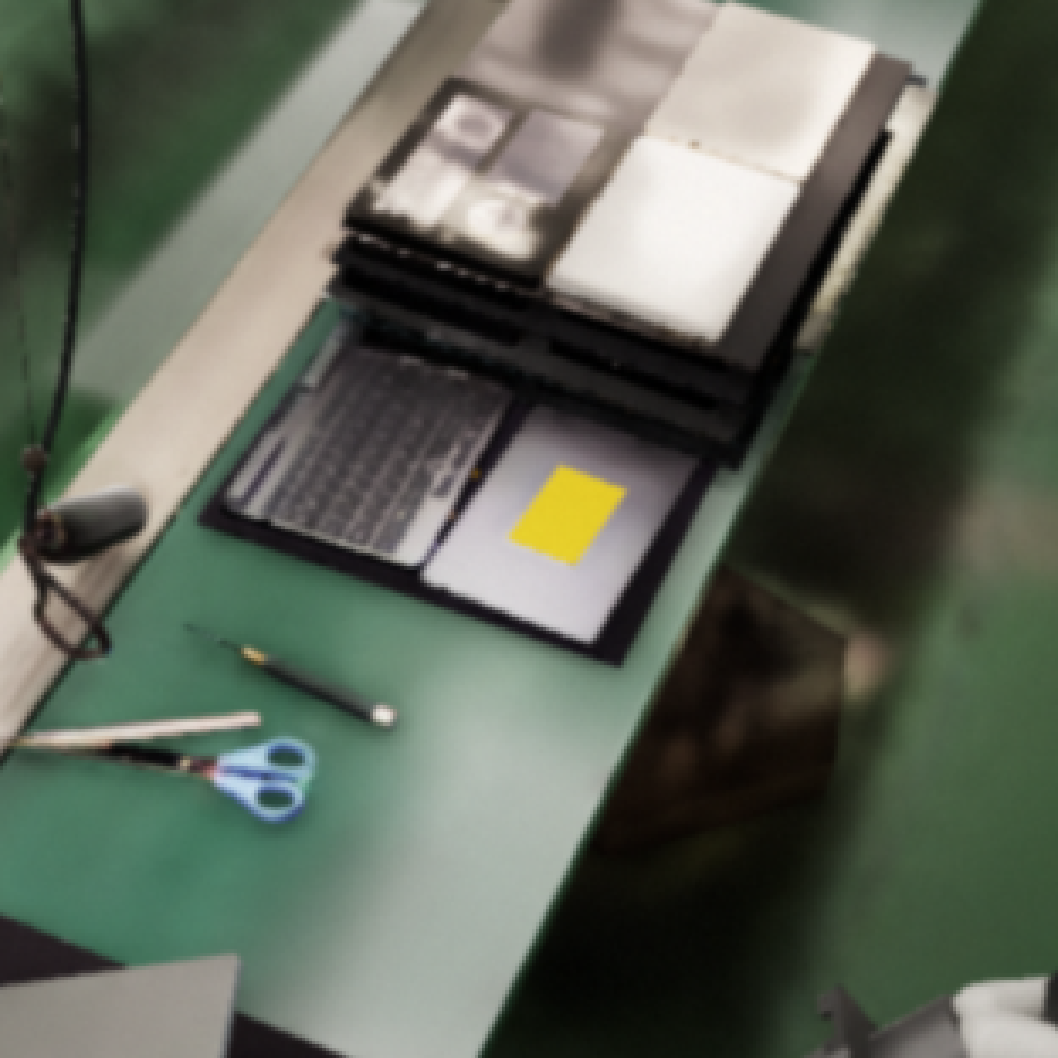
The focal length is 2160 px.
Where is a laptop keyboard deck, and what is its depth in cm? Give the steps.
Pixel: (334, 473)
Endpoints: (272, 422), (471, 484)
Apparent span = √((471 − 272)² + (484 − 422)²) = 208 px
Real span ≈ 14.4 cm
Depth = focal length × real span / apparent span = 2160 × 14.4 / 208 = 149.5 cm
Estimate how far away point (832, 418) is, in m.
2.668
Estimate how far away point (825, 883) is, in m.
2.193
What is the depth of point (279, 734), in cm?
130.3
